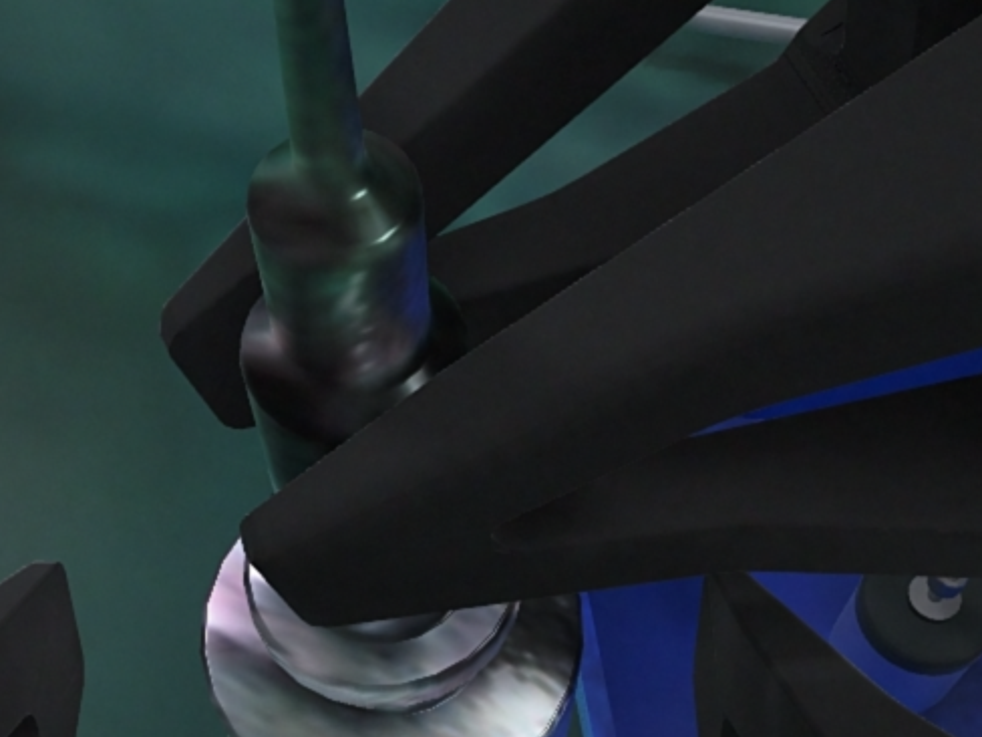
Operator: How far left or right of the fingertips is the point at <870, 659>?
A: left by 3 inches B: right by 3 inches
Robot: B: right by 3 inches
